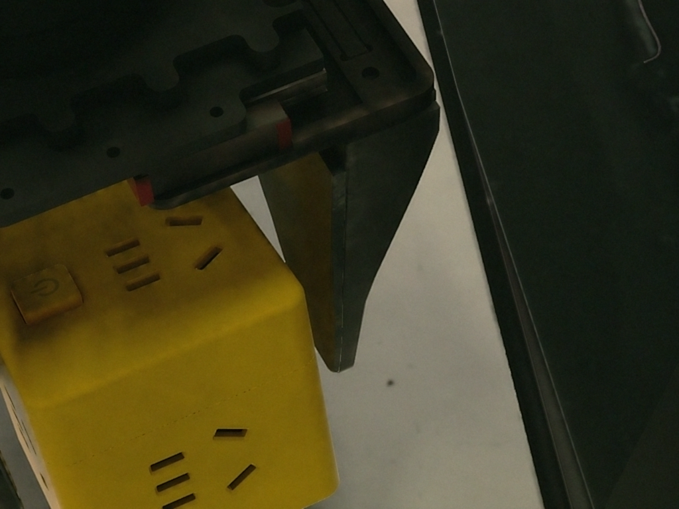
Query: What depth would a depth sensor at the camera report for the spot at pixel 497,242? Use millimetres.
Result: 495 millimeters.
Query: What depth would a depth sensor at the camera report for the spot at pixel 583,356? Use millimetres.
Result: 451 millimeters.
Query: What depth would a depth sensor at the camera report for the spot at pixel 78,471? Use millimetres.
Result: 355 millimeters.
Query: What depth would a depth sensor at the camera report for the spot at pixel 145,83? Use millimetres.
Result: 318 millimeters.
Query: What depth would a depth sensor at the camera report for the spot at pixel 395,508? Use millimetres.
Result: 425 millimeters.
